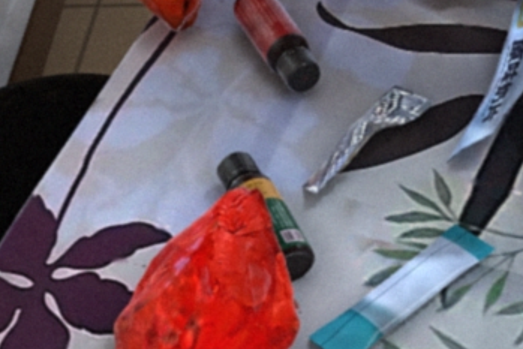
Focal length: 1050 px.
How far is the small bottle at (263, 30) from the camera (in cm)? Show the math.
True size: about 2.5 cm
Opposite edges: (250, 40), (287, 14)
Apparent size = sqrt((287 - 250)^2 + (40 - 14)^2) = 45 px
Distance = focal length * true size / apparent size = 1050 * 2.5 / 45 = 58.3 cm
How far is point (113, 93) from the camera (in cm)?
58.8
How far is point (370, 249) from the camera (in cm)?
50.1
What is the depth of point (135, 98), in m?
0.584
